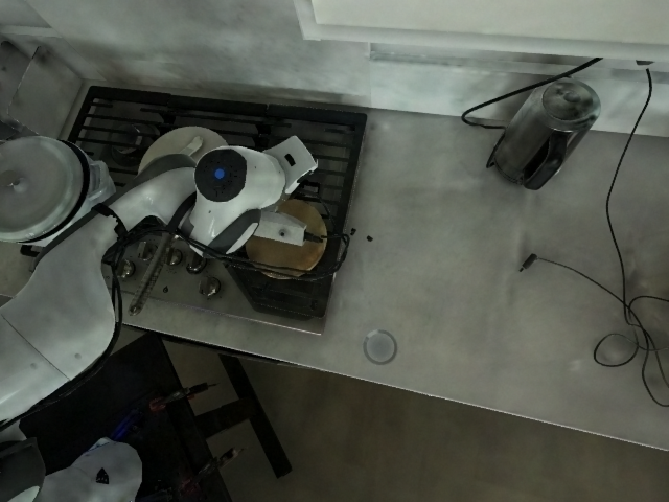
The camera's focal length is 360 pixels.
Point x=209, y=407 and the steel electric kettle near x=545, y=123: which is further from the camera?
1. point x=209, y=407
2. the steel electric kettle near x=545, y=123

1. point x=209, y=407

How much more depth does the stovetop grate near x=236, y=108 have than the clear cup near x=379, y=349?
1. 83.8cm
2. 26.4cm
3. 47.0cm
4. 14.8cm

4. 14.8cm

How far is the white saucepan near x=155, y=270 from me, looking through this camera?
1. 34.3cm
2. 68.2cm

2. 68.2cm

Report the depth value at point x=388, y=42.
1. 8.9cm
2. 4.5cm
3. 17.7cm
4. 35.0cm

4. 35.0cm

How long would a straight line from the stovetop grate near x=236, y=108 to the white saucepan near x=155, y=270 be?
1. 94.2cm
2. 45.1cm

2. 45.1cm

